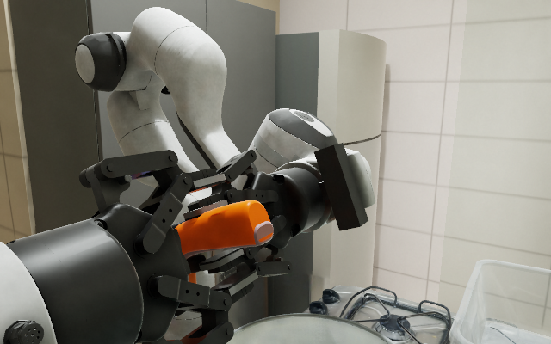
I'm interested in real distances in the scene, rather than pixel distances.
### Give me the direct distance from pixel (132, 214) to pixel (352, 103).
1.68 m

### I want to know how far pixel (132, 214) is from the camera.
0.24 m

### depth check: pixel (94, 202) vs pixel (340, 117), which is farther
pixel (340, 117)

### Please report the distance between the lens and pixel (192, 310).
0.28 m

